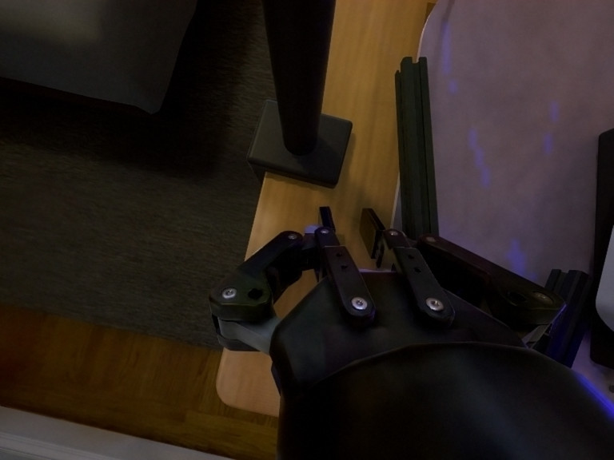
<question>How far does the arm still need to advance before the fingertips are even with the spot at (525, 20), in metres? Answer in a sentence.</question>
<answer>The gripper's remaining advance to be level with the spot at (525, 20) is 0.124 m.</answer>
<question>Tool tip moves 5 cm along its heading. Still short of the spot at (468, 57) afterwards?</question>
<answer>yes</answer>
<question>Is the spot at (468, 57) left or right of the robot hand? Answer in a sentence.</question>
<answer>The side of the gripper that the spot at (468, 57) is on is the right.</answer>
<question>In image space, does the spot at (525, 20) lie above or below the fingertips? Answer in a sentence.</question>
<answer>In the picture, the spot at (525, 20) is above the fingertips.</answer>
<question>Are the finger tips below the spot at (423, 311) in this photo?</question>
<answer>No.</answer>
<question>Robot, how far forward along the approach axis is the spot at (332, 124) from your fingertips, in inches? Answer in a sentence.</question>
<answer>Only counting the approach direction, the spot at (332, 124) is forward of the fingertip plane by 2.1 in.</answer>
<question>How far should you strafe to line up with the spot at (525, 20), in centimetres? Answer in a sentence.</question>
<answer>The left/right displacement of the spot at (525, 20) relative to the tool tip is 18.1 cm right.</answer>
